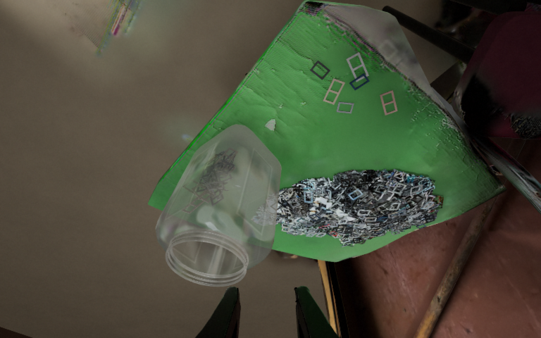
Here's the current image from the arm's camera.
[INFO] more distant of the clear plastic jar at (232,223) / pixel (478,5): pixel (478,5)
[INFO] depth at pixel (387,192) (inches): 16.9
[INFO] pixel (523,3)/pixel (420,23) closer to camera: pixel (523,3)
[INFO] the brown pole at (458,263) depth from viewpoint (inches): 22.9
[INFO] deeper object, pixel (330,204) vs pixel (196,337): pixel (330,204)
